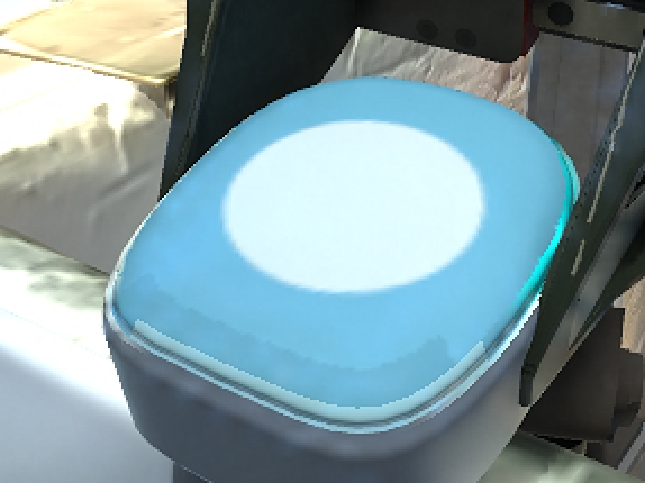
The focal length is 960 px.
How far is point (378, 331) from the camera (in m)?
0.14
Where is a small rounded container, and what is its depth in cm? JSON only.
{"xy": [284, 369], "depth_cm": 14.0}
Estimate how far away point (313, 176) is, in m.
0.17
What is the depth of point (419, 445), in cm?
13.7
